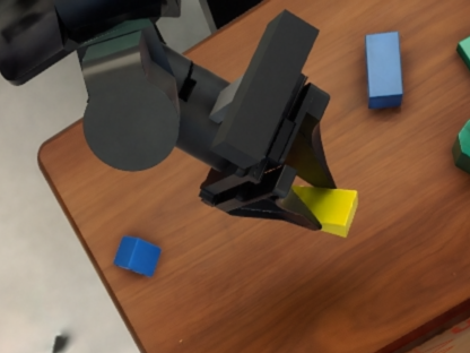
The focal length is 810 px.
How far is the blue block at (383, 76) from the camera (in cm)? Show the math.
Real size ≈ 6.5 cm
Edges: (380, 32), (386, 107)
Size in pixels = sqrt((386 - 380)^2 + (107 - 32)^2) = 75 px
Distance from the camera = focal length * real size / size in pixels = 810 * 6.5 / 75 = 70.2 cm
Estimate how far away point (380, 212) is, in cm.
72.5
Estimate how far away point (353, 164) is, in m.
0.738
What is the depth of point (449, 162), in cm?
71.9
